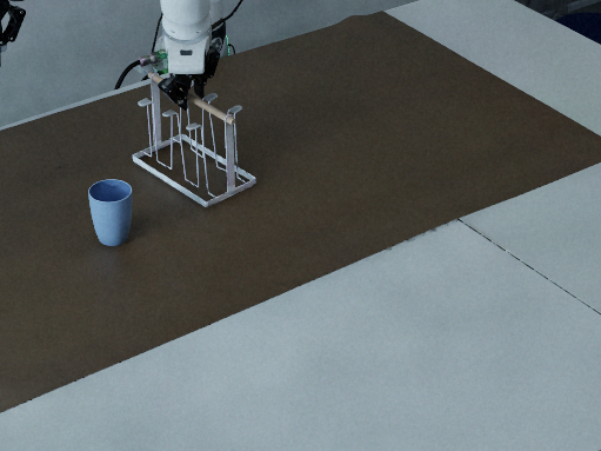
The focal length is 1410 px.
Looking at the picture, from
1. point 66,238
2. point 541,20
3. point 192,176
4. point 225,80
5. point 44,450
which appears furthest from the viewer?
point 541,20

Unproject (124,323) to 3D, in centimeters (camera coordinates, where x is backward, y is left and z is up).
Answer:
(-239.5, 30.0, -16.6)

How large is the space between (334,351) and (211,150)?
2.246 feet

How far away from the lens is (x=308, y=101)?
304.5cm

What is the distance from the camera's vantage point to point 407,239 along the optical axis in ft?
8.574

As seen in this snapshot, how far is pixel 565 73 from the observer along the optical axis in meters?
3.212

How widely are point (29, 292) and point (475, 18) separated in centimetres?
146.9

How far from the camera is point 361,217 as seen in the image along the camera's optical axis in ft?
8.777

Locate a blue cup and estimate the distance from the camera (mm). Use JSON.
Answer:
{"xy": [112, 204], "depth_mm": 2518}

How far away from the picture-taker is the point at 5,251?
2.565 m

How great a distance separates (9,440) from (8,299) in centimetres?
36.0

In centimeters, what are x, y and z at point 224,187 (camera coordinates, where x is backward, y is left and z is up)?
(-275.8, 15.0, 7.4)

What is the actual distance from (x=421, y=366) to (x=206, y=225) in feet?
1.814

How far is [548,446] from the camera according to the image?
7.100 ft

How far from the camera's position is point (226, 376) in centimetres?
228.8

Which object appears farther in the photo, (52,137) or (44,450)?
(52,137)

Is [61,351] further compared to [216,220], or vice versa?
[216,220]

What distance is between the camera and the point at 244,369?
230.4cm

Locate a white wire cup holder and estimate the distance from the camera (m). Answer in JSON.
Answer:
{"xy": [157, 136], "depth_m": 2.843}
